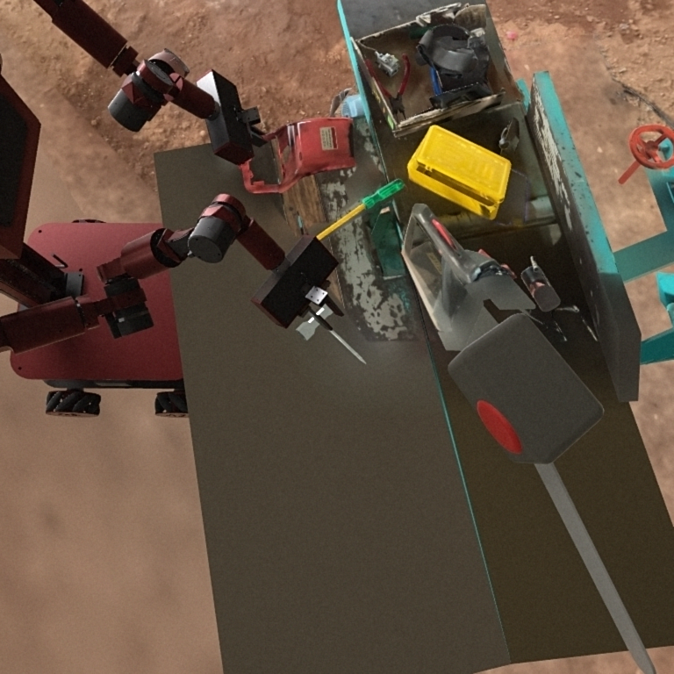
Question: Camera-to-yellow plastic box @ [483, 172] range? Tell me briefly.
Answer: Roughly 114.3cm from the viewpoint.

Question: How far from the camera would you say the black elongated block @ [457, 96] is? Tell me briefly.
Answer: Maybe 119.8cm.

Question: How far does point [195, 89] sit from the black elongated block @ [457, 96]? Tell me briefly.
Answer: About 56.7cm apart.

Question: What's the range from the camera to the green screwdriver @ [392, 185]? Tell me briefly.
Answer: Somewhere near 117.7cm.

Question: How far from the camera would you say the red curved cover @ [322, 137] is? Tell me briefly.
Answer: Roughly 108.6cm from the viewpoint.

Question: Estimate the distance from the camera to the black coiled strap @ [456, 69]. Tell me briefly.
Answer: That's 120.6cm.

